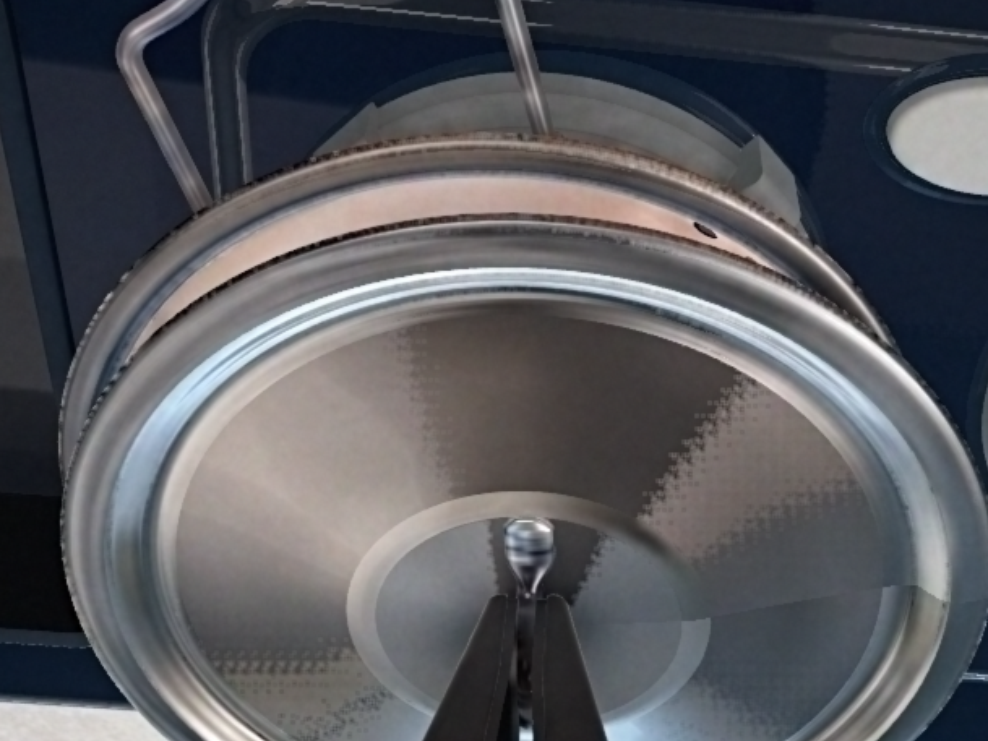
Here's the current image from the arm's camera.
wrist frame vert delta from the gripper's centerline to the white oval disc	Up: 4.1 cm.
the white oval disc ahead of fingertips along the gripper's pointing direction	5.6 cm.
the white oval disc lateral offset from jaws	Right: 5.1 cm.
